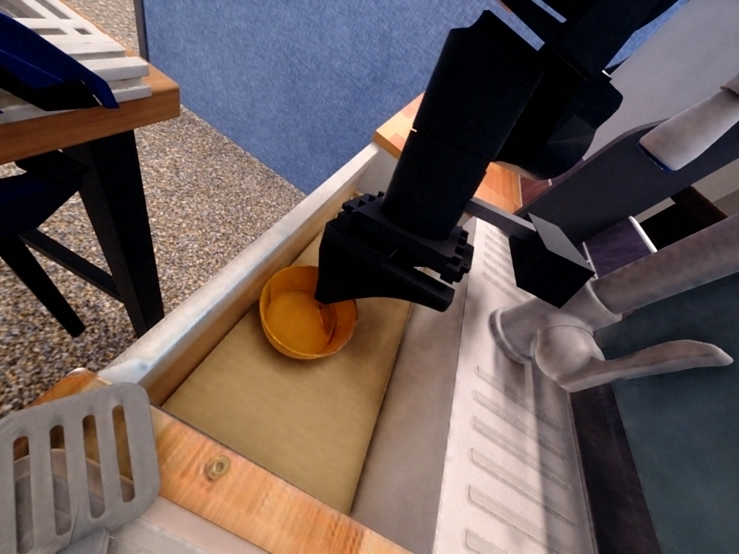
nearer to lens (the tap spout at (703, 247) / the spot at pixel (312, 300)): tap spout at (703, 247)
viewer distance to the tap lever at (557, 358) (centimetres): 16.7
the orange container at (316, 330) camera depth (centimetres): 24.6
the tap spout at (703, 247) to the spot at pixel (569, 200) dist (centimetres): 17.6
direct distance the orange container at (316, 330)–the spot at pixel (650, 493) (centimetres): 22.7
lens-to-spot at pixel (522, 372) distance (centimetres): 21.3
